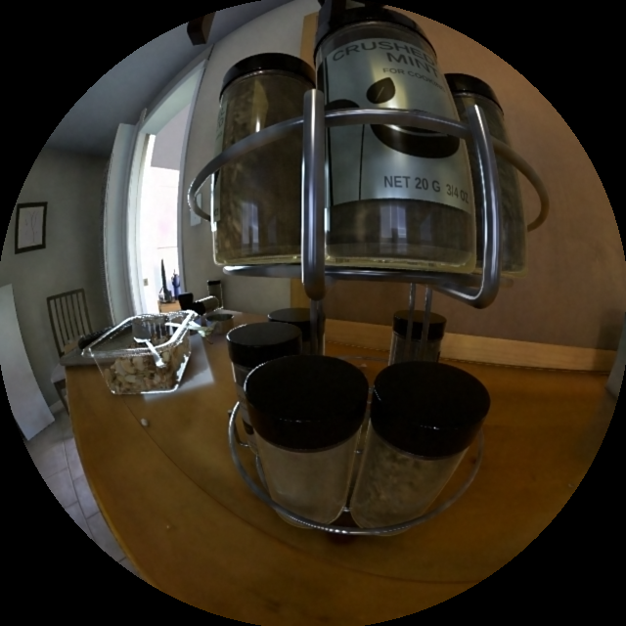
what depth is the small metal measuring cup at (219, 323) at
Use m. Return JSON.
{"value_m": 0.417}
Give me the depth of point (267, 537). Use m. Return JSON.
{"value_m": 0.078}
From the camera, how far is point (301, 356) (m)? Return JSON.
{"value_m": 0.094}
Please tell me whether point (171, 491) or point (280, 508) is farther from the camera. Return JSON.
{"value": "point (171, 491)"}
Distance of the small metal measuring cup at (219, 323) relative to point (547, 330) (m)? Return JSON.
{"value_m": 0.605}
